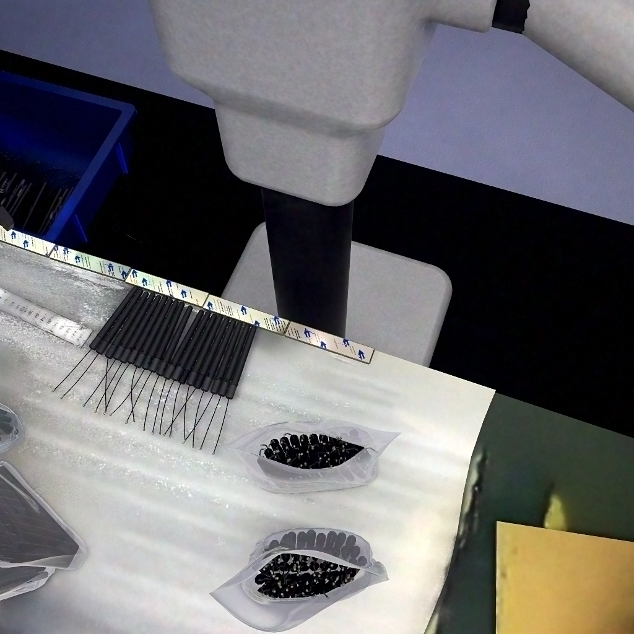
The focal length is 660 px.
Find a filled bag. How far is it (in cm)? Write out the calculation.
Pixel: (356, 449)
Endpoints: (239, 459), (381, 453)
Size in pixels = sqrt((381 - 239)**2 + (459 - 453)**2) = 142 px
Actual size ~ 13.0 cm
Depth = focal length * actual size / size in pixels = 660 * 13.0 / 142 = 60.4 cm
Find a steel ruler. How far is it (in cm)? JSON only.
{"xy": [20, 308], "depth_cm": 87.4}
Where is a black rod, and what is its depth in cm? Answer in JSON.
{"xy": [158, 354], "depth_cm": 83.3}
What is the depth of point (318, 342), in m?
0.844
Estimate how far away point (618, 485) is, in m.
0.765
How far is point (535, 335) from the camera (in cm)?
168.2
